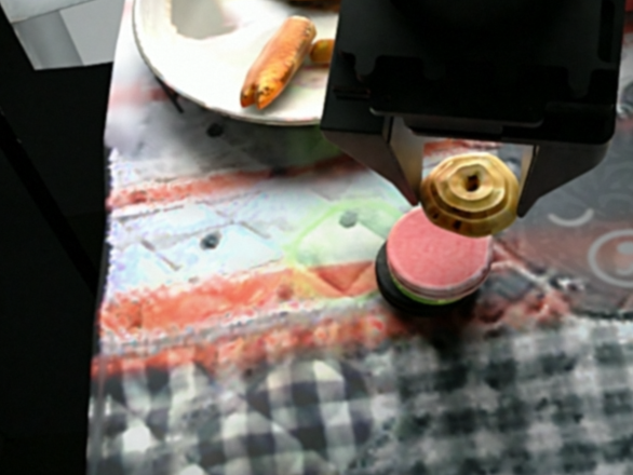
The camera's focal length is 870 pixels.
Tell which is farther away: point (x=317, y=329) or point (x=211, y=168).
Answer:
point (x=211, y=168)
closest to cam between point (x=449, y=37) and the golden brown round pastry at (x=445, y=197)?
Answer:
point (x=449, y=37)
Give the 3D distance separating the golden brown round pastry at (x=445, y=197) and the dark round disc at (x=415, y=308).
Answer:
about 5.8 cm
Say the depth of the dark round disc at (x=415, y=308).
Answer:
about 36.5 cm
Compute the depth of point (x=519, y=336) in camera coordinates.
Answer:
about 36.1 cm
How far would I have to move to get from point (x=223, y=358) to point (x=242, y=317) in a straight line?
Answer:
about 2.1 cm
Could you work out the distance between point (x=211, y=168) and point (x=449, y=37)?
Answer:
about 20.8 cm
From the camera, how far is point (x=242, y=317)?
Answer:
about 38.1 cm
